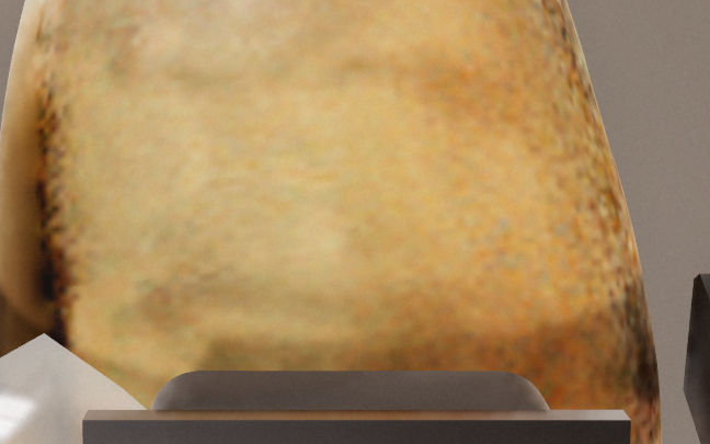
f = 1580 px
how far between the surface at (323, 18) and the surface at (540, 27)
Give it in centimeters. Reply in plain English. Looks like 2.5 cm.
Could you work out the distance between the surface at (493, 49) and the surface at (648, 423) in centimeters? Reply in plain English. Around 4.4 cm, point to point.
If I'm looking through this camera, how far away is the surface at (540, 27) in centimeters? Reply in plain English. 16.9 cm from the camera.
The surface at (409, 137) is how far from the surface at (523, 122) in centimeters? Reply in plain English. Straight line: 1.3 cm.
Range to the surface at (323, 18) in centimeters? Reply in plain English. That's 16.0 cm.
